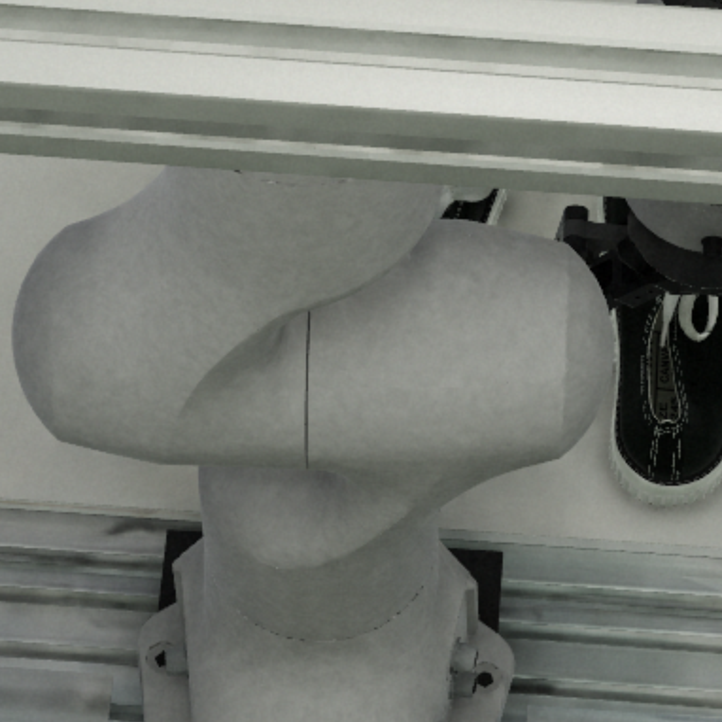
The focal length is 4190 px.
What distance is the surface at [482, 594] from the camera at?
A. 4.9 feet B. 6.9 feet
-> B
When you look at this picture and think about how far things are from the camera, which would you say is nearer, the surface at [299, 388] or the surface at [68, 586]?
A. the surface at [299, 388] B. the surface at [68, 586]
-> A
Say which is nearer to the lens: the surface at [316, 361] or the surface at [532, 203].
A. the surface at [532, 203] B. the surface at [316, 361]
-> B
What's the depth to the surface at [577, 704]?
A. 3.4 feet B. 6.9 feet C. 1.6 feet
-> B
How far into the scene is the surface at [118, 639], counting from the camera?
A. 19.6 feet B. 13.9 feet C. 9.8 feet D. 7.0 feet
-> D
